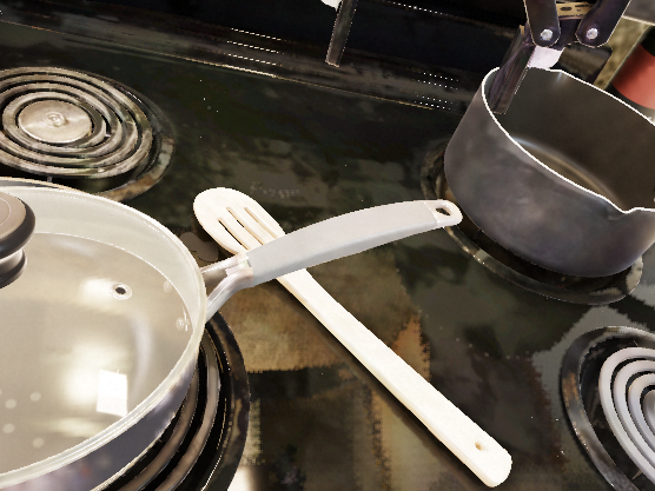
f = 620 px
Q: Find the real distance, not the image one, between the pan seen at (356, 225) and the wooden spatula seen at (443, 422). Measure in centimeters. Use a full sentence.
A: The distance separating the pan seen at (356, 225) and the wooden spatula seen at (443, 422) is roughly 14.1 cm.
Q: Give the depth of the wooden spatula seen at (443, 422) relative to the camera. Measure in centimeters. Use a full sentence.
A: The distance between the lens and the wooden spatula seen at (443, 422) is 40.2 cm.
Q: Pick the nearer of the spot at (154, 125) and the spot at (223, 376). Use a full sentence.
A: Weighing the spot at (154, 125) against the spot at (223, 376) for camera distance, the nearer is the spot at (223, 376).
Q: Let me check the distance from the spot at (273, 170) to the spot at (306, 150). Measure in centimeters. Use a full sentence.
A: Measured point to point, the spot at (273, 170) and the spot at (306, 150) are 5.1 cm apart.
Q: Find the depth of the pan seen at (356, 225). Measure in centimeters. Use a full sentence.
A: The pan seen at (356, 225) lies at roughly 37.7 cm from the camera.
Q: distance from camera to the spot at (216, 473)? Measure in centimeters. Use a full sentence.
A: The spot at (216, 473) is at a depth of 33.9 cm.
